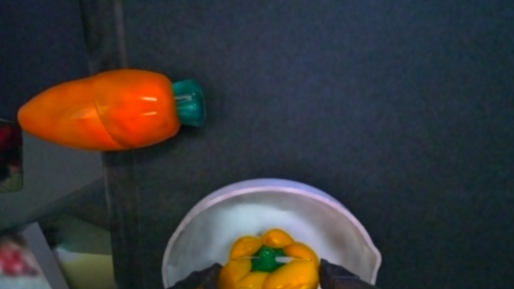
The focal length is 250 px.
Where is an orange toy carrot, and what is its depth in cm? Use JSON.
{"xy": [69, 112], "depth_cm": 10.9}
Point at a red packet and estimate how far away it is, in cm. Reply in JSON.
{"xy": [0, 143], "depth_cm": 30.7}
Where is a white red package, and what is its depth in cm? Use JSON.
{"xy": [30, 269], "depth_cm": 32.9}
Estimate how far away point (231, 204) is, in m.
0.157
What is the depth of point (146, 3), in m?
0.127
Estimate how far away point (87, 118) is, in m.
0.110
